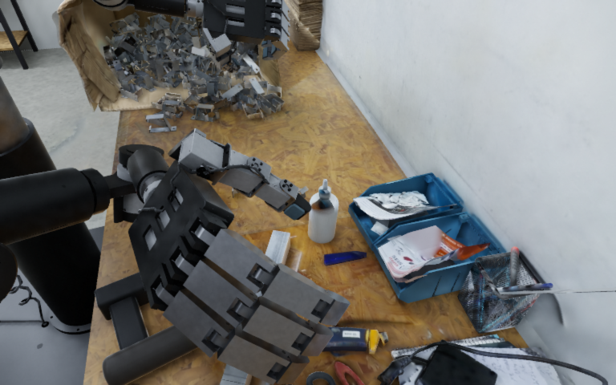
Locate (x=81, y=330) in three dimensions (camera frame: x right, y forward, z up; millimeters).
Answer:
(-573, 991, -348)

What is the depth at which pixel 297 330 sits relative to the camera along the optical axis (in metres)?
0.336

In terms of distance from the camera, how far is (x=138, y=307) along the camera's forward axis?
1.898 feet

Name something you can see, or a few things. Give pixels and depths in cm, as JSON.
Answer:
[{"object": "mesh pen holder", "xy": [492, 314], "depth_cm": 56.1}, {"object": "printed packaging", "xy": [425, 241], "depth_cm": 65.9}]

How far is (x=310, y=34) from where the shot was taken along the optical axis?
4.338 feet

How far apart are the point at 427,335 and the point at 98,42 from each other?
1138 mm

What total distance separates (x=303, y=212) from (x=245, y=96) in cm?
66.9

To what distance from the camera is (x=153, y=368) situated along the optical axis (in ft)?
1.719

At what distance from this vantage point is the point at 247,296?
1.049ft

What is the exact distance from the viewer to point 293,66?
1.272 m

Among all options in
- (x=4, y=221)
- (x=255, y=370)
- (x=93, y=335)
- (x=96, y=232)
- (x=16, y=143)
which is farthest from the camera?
(x=96, y=232)

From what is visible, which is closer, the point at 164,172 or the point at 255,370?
the point at 255,370

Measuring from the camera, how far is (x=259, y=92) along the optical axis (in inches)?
41.54

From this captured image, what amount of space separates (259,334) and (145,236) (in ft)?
0.587

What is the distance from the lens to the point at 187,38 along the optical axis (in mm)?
1203

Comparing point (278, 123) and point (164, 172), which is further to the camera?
point (278, 123)

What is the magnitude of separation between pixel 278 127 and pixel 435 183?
436mm

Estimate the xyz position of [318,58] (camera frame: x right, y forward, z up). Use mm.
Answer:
(37, 1323, 451)
